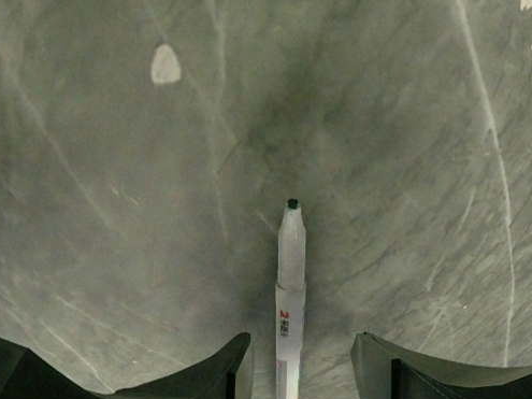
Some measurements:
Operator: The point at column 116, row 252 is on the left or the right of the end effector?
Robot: left
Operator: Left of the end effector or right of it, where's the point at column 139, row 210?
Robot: left
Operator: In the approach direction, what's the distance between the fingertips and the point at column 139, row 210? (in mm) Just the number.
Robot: 8
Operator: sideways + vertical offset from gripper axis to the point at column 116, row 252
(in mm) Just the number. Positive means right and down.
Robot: -68, -29
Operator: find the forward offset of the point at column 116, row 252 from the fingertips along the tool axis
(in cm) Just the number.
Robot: 0.8
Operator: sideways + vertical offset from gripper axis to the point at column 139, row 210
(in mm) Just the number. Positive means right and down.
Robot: -54, -48
